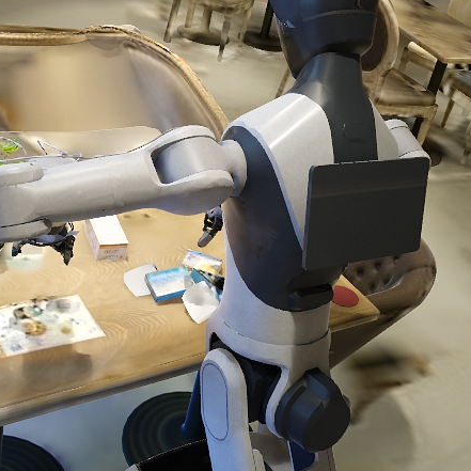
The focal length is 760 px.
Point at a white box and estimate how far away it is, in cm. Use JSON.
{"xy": [99, 229], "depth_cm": 194.7}
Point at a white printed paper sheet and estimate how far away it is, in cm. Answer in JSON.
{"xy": [35, 325], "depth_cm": 166.3}
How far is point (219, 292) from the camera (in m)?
1.856
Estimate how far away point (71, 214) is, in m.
1.136
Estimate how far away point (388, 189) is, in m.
1.284
